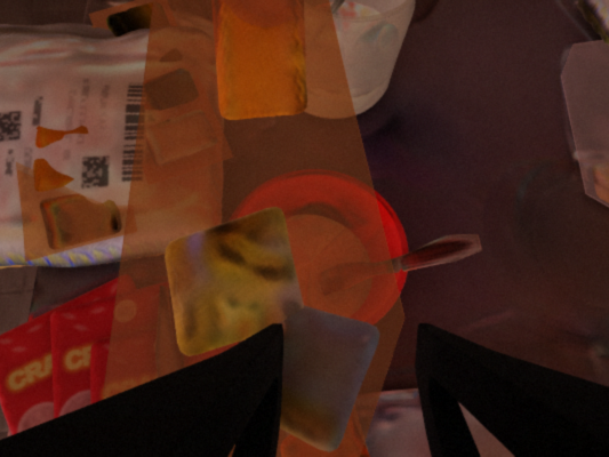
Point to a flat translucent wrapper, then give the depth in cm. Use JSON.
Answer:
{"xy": [602, 151], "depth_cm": 32.8}

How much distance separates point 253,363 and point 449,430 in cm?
4.8

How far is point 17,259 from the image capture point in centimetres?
27.9

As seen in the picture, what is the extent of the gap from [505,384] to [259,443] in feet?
0.180

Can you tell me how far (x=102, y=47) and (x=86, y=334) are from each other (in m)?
0.194

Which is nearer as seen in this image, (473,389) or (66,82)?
(473,389)

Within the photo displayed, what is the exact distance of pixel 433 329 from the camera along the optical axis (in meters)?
0.101

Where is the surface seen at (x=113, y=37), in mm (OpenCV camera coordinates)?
(-136, -137, 323)

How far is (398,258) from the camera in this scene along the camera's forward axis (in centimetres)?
24.8

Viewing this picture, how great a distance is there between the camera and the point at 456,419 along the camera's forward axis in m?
0.095

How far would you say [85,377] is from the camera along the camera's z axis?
0.261 m

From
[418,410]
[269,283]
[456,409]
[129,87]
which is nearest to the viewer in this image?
[456,409]

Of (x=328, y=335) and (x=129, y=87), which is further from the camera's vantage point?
(x=129, y=87)

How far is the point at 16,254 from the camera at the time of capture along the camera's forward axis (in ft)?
0.902

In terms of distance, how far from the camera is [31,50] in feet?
1.000

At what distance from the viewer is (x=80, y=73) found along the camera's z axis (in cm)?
30.1

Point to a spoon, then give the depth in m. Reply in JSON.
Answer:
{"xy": [466, 245], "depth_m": 0.223}

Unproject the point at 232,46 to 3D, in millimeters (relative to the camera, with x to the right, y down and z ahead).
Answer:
(-24, -62, 151)

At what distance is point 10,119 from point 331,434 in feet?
0.947
